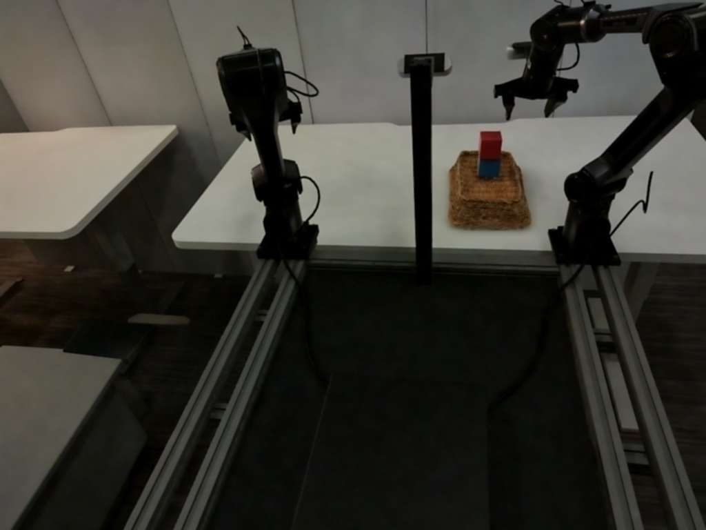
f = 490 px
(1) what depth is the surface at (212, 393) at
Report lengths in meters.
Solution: 0.80 metres
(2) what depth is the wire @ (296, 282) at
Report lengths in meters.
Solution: 0.98 metres
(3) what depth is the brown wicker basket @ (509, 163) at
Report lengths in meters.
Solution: 1.26 metres
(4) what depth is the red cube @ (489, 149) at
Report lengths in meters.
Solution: 1.14 metres
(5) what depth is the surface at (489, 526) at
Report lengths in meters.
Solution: 0.55 metres
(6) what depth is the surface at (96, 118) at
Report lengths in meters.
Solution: 1.89 metres
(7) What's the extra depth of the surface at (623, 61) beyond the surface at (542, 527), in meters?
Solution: 0.82 metres
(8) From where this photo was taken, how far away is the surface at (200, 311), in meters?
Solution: 2.15 metres
